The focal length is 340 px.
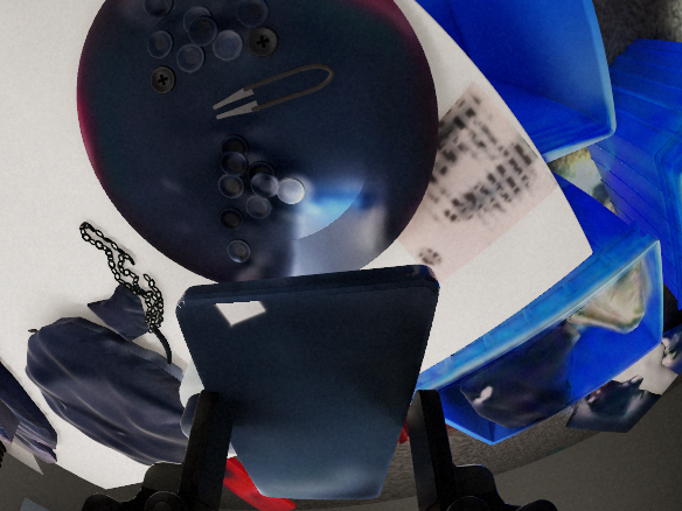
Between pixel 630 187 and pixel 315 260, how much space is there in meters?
1.02

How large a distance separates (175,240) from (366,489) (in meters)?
0.21

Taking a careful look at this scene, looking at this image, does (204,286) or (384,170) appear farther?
(384,170)

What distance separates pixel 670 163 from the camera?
0.44 meters

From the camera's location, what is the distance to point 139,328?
1.000 feet

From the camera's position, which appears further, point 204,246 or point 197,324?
point 204,246

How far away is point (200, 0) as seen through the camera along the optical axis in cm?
14.6

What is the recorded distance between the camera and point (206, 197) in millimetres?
225

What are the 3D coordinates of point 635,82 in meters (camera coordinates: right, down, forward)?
(0.836, -0.476, 0.599)

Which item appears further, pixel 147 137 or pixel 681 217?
pixel 681 217

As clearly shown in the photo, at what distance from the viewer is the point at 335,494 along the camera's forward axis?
0.14 meters

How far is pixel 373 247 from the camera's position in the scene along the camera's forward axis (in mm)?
238

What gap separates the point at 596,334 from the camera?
938 mm

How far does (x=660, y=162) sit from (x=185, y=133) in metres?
0.85

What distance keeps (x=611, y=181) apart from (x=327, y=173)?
3.801 ft

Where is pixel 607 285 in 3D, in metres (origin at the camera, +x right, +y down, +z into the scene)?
(0.568, 0.067, 0.560)

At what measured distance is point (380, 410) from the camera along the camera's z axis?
99mm

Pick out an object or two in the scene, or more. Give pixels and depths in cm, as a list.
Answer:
- small thread snips [246,90]: 17.6 cm
- blue phone [304,429]: 10.6 cm
- button [257,14]: 15.3 cm
